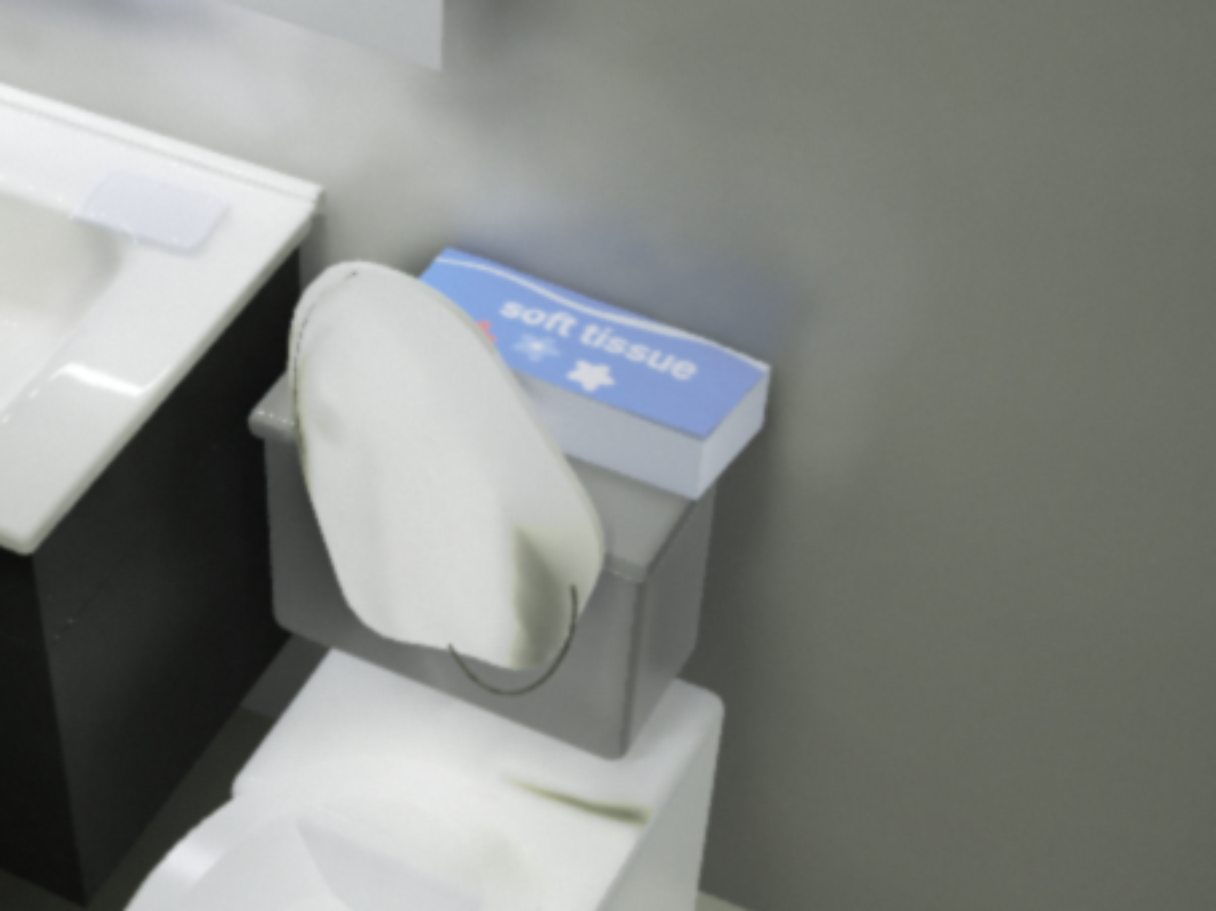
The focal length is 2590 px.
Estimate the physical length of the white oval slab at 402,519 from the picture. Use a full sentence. In the real world, the longest dimension of the white oval slab at 402,519 is about 40 cm.
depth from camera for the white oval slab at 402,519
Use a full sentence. Looking through the camera, the white oval slab at 402,519 is about 234 cm away.
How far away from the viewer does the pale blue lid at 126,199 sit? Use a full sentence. The range from the camera to the pale blue lid at 126,199 is 243 cm.
